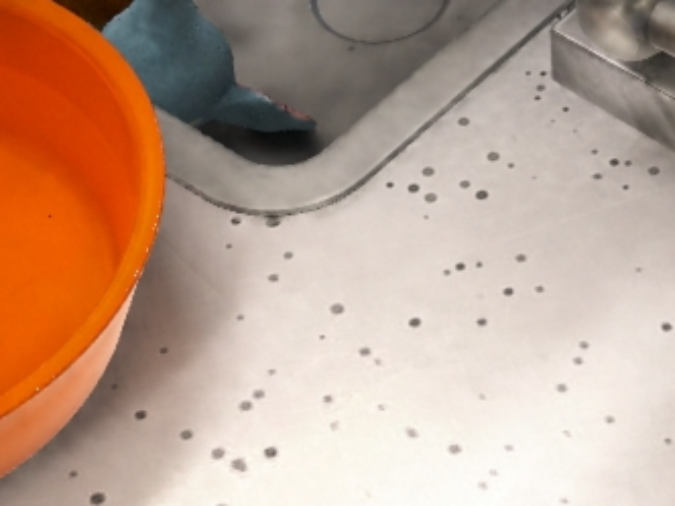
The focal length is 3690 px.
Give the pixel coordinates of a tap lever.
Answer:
(629, 1)

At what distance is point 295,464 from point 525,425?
0.177 ft

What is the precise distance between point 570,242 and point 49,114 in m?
0.133

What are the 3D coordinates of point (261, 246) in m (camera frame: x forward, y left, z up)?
(0.897, 0.019, 0.001)

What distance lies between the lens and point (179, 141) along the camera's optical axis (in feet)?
3.016

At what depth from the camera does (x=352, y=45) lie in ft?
3.394

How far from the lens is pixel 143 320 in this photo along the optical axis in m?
0.885

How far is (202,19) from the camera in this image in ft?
3.288

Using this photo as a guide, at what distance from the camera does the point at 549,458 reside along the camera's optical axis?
845 mm

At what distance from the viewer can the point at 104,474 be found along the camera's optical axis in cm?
85.5

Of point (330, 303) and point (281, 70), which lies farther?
point (281, 70)

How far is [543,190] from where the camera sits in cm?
90.0

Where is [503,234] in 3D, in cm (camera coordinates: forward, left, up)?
(89.2, -4.0, 0.4)

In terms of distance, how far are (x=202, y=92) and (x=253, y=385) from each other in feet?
0.499

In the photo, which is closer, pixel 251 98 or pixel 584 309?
pixel 584 309

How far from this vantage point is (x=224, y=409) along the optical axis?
0.864 metres

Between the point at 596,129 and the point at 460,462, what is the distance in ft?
0.355

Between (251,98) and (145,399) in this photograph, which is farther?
(251,98)
